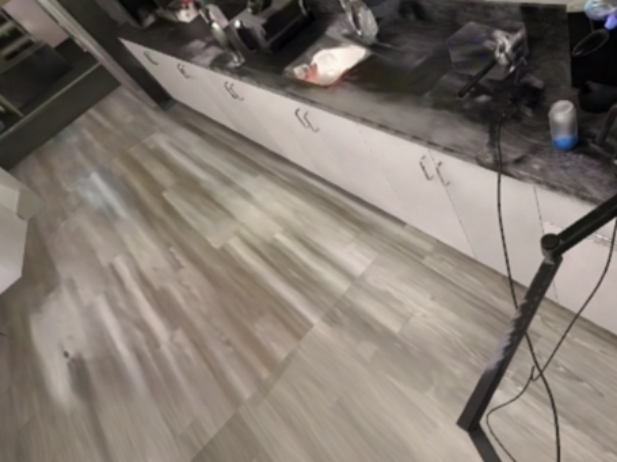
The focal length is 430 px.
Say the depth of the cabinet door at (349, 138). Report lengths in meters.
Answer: 1.9
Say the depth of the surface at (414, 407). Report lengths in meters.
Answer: 1.7
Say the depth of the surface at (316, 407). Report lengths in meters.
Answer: 2.0
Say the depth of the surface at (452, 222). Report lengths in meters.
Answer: 1.7
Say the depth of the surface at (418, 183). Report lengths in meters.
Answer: 1.7
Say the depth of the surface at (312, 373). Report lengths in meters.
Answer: 2.1
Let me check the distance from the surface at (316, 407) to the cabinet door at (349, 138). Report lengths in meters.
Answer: 1.2
